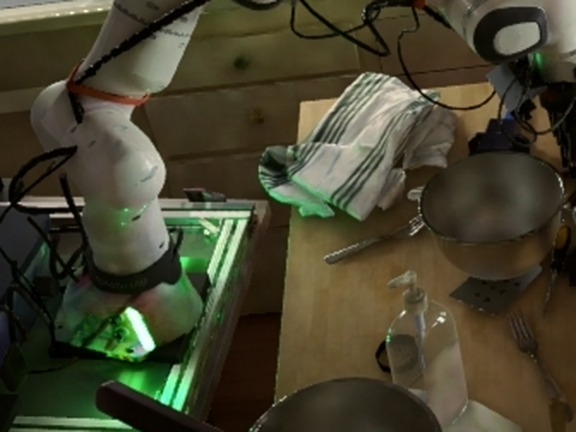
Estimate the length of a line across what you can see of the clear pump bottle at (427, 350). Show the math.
True size ~ 9.5 cm
Endpoints: (389, 358), (459, 344)
Apparent size = sqrt((459 - 389)**2 + (358 - 344)**2) = 71 px
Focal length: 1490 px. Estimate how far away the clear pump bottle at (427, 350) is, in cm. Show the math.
Depth = focal length * true size / apparent size = 1490 * 9.5 / 71 = 199.4 cm
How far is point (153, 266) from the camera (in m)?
2.115
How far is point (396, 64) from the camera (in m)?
3.042
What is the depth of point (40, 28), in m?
2.920
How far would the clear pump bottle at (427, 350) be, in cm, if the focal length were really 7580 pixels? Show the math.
Depth = focal length * true size / apparent size = 7580 * 9.5 / 71 = 1014.2 cm
